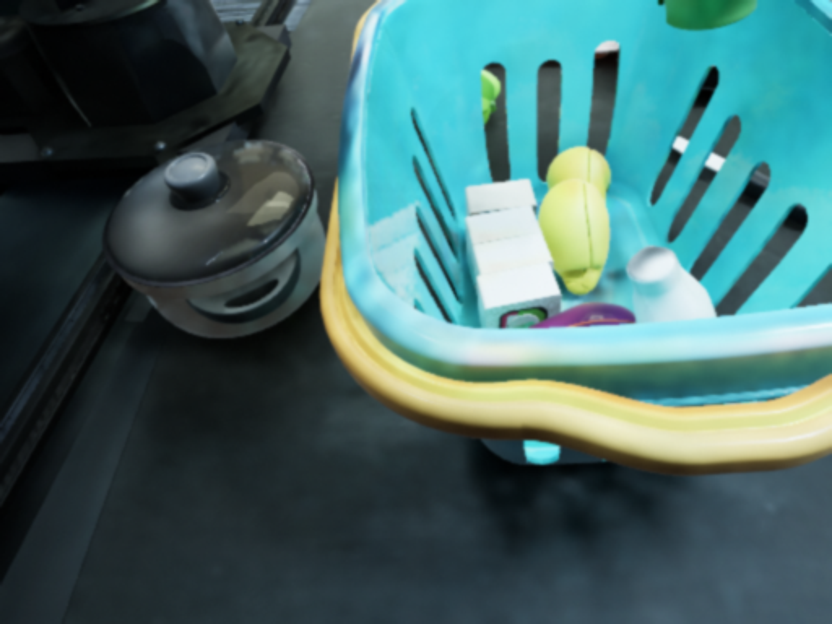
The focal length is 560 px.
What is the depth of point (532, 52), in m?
0.307
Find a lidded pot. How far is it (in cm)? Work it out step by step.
Pixel: (207, 212)
Edge pixels: (102, 248), (313, 178)
Apparent size = √((313 - 102)² + (248 - 178)²) = 222 px
Real size ≈ 11.6 cm
Distance from the camera = focal length × real size / apparent size = 560 × 11.6 / 222 = 29.3 cm
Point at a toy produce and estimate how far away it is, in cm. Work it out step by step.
Pixel: (576, 189)
Edge pixels: (538, 219), (609, 221)
Apparent size = √((609 - 538)² + (221 - 219)²) = 71 px
Real size ≈ 3.5 cm
Distance from the camera = focal length × real size / apparent size = 560 × 3.5 / 71 = 27.6 cm
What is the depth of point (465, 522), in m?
0.244
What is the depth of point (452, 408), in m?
0.134
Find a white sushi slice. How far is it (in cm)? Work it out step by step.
Pixel: (501, 260)
Edge pixels: (472, 264), (547, 250)
Apparent size = √((547 - 472)² + (264 - 250)²) = 76 px
Real size ≈ 3.8 cm
Distance from the camera = focal length × real size / apparent size = 560 × 3.8 / 76 = 28.0 cm
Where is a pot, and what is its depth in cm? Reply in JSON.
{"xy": [291, 281], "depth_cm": 28.5}
